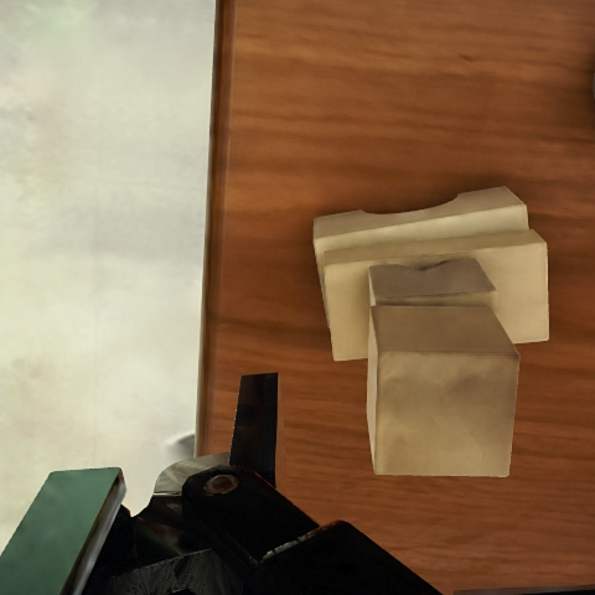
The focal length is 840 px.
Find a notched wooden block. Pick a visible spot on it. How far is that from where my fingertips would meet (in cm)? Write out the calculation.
Where the fingertips would meet: pixel (462, 386), depth ≈ 17.2 cm
Notched wooden block: pixel (438, 284), depth ≈ 20.6 cm
Forward = object depth − fingertip depth = 20.6 − 17.2 = 3.4 cm
Right of the fingertips ≈ 0.1 cm
Down from the fingertips ≈ -2.1 cm
Total distance = √(forward² + right² + down²) = √(3.4² + 0.1² + (-2.1)²) = 4.0 cm
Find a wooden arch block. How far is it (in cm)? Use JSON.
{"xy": [497, 212], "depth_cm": 23.7}
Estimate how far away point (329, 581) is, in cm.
9.1
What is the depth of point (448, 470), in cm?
18.0
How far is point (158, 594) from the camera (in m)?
0.113
